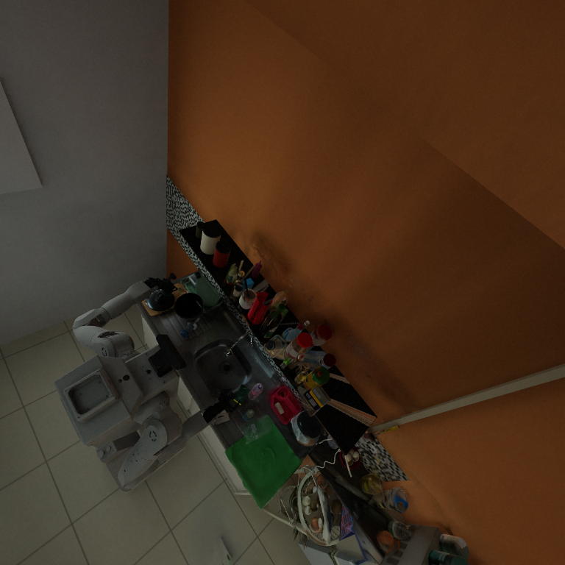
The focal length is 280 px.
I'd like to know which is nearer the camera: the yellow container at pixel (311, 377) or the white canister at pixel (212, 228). the yellow container
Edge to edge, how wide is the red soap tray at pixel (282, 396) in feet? 0.5 ft
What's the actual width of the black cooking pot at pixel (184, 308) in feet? 0.7 ft
